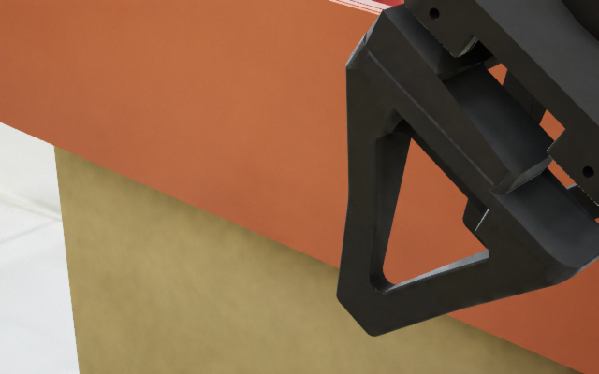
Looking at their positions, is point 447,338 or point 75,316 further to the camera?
point 75,316

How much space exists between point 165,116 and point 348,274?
12.75 inches

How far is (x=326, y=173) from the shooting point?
62.2cm

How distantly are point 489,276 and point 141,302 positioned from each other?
505 millimetres

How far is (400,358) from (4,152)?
4.713 feet

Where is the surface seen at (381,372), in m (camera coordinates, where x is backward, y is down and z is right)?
(-0.689, 0.084, 0.037)

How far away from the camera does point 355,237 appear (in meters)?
0.362

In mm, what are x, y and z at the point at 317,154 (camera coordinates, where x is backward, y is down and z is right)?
(-623, -13, 7)

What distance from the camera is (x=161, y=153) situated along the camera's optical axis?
27.17 inches

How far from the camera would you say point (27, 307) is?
5.416ft

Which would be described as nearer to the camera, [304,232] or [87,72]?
[304,232]

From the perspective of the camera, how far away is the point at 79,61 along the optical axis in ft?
2.333

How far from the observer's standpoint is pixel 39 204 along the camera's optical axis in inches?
74.53

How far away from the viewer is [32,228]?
1829 millimetres

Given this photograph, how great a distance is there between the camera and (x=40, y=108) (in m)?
0.743

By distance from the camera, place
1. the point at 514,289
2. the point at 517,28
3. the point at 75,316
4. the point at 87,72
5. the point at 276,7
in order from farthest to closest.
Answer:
the point at 75,316 → the point at 87,72 → the point at 276,7 → the point at 514,289 → the point at 517,28

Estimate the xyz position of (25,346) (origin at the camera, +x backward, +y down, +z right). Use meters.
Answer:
(-1.574, 0.166, -0.284)

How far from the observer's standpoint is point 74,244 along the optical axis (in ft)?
2.782

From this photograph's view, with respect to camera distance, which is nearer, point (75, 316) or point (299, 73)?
point (299, 73)

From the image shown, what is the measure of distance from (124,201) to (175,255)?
0.045 meters

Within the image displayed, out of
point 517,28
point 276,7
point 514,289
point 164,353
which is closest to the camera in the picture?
point 517,28

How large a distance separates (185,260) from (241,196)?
12.2 cm

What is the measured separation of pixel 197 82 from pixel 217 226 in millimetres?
110
